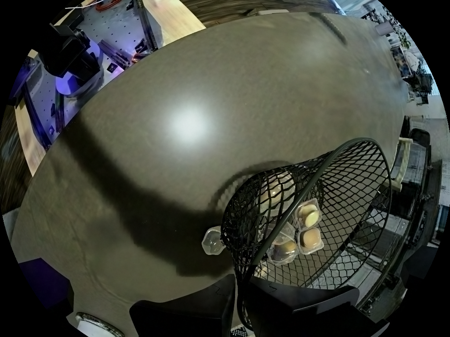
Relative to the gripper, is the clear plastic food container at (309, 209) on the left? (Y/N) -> N.
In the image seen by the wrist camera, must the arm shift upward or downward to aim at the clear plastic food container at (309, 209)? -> up
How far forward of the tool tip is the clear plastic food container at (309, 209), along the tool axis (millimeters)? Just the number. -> 71
